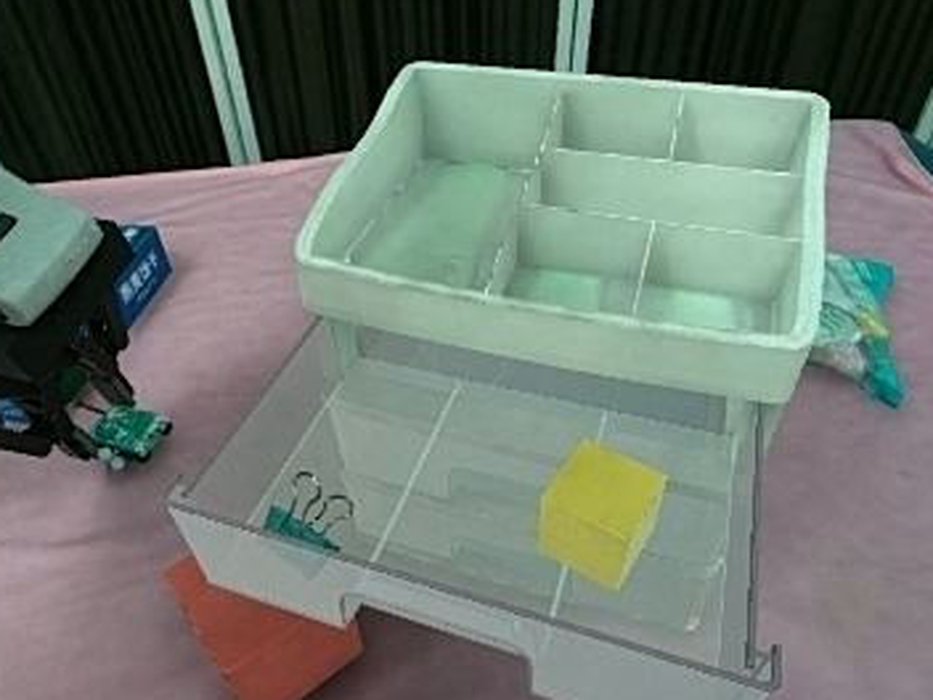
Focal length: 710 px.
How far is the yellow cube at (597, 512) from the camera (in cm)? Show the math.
Physical span ≈ 4.8 cm
Edge pixels: (569, 564), (627, 459)
Span in pixels = √((627 - 569)² + (564 - 459)²) = 120 px
Depth = focal length · physical span / span in pixels = 710 · 4.8 / 120 = 28.4 cm
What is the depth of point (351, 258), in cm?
34.6
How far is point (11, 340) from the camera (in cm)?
33.1
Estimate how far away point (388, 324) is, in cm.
31.5
